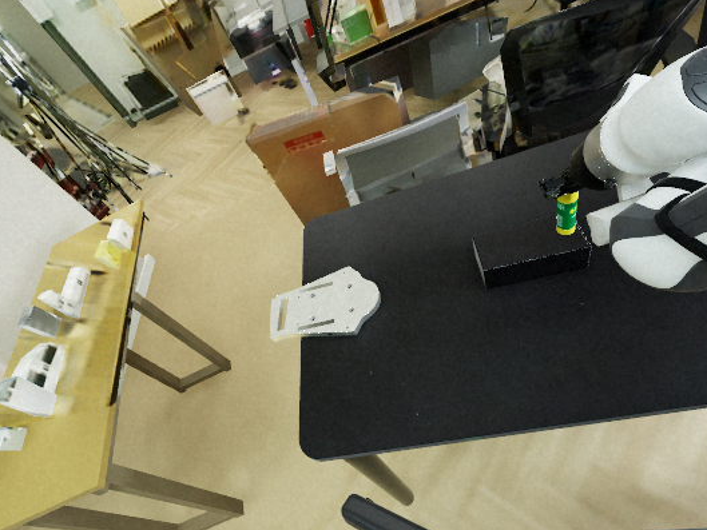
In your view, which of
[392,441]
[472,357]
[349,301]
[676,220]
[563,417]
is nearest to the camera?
[676,220]

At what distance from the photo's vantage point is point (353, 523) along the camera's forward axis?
486mm

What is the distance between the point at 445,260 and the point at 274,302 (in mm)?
452

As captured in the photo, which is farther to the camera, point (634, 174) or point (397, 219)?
point (397, 219)

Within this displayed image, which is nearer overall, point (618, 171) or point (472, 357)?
point (618, 171)

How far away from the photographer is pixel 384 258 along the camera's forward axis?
1.011 meters

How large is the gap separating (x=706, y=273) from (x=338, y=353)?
665 millimetres

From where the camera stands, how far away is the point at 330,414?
2.639ft

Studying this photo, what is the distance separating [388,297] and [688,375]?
0.545m

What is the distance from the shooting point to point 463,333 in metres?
0.818

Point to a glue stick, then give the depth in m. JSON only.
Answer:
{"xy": [568, 226], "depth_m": 0.718}

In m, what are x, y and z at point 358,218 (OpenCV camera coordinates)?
(0.015, -0.137, 1.136)

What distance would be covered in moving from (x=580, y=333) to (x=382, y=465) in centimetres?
57.7

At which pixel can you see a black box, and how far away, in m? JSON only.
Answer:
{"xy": [492, 248], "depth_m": 0.832}

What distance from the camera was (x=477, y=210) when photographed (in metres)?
1.004

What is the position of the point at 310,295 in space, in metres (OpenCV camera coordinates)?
(-0.111, 0.080, 0.995)

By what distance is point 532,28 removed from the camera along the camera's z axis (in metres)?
1.043

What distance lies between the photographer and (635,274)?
0.404 meters

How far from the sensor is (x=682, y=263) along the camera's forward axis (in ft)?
1.157
